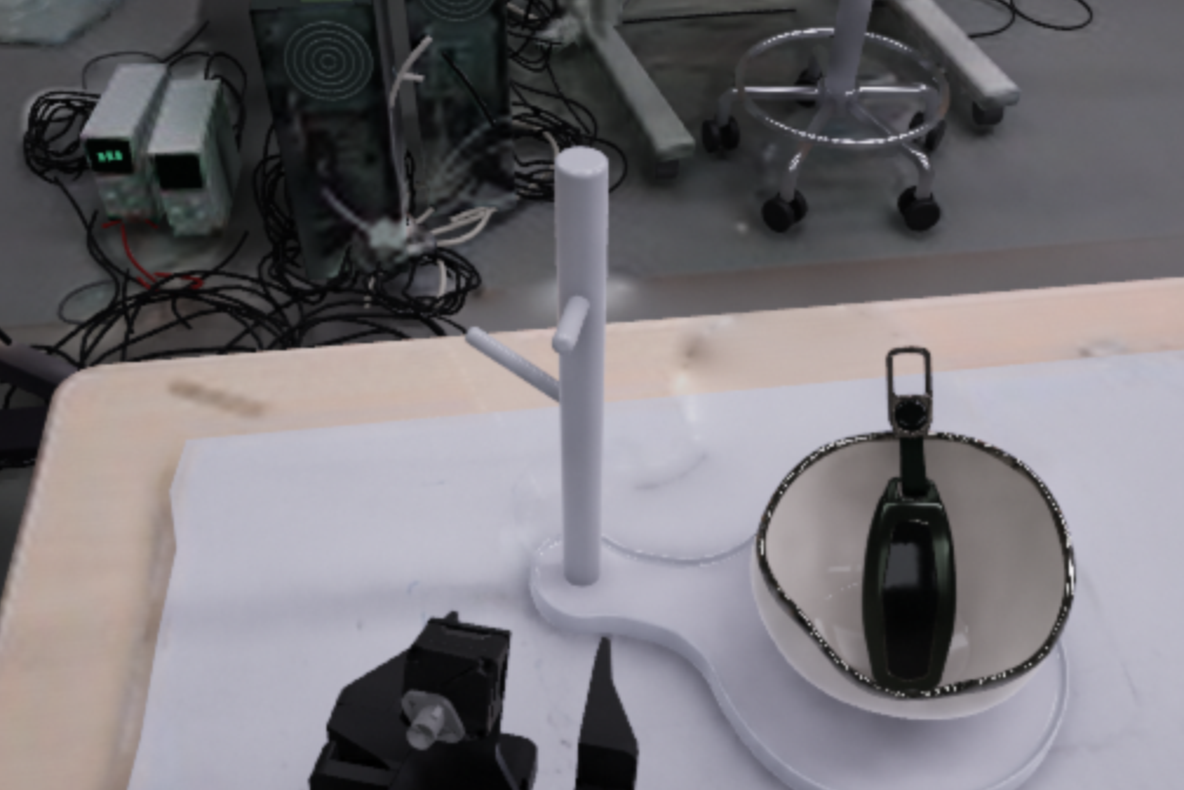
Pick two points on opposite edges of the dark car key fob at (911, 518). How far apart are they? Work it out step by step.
Physical size ≈ 3.4 cm
Edge pixels: (872, 518), (948, 518)
Apparent size = 948 - 872 = 76 px
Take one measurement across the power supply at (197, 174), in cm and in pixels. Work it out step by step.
Physical size ≈ 27.2 cm
Edge pixels: (174, 80), (213, 236)
Apparent size = √((213 - 174)² + (236 - 80)²) = 161 px
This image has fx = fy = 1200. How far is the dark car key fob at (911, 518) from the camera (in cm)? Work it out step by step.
Depth = focal length × physical size / apparent size = 1200 × 3.4 / 76 = 53.7 cm
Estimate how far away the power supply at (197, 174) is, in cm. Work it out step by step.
Depth = focal length × physical size / apparent size = 1200 × 27.2 / 161 = 202.7 cm
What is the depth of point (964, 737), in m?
0.542
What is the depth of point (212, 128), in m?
1.943
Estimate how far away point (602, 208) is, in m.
0.434
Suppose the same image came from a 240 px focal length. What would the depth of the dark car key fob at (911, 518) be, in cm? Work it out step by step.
Depth = focal length × physical size / apparent size = 240 × 3.4 / 76 = 10.7 cm
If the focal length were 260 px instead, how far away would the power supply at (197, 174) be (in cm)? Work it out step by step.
Depth = focal length × physical size / apparent size = 260 × 27.2 / 161 = 43.9 cm
